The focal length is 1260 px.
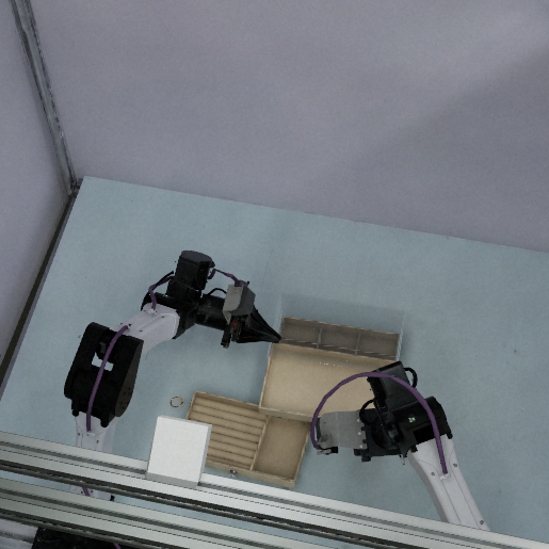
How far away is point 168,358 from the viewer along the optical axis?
239.3cm

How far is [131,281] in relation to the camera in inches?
98.01

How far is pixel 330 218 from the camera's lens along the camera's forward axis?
2561 mm

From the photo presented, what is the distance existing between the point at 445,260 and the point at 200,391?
562 mm

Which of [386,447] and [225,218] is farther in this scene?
[225,218]

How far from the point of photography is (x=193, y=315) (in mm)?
2171

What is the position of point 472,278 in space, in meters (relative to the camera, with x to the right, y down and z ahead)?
(0.389, 0.008, 2.473)

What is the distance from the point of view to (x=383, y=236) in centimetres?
253.3

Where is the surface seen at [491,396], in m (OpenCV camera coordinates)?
(0.403, 0.225, 2.333)

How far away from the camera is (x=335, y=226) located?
2549mm

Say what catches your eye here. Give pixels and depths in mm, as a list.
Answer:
- beige jewelry box (328,337): 2289 mm

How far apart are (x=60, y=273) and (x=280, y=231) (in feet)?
1.477

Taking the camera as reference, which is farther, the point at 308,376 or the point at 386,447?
the point at 308,376

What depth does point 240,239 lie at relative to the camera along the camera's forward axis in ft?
8.327

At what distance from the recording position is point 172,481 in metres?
1.207

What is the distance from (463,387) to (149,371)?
0.589m

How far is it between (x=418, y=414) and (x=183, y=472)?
0.637 m

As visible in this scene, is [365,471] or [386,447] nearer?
[386,447]
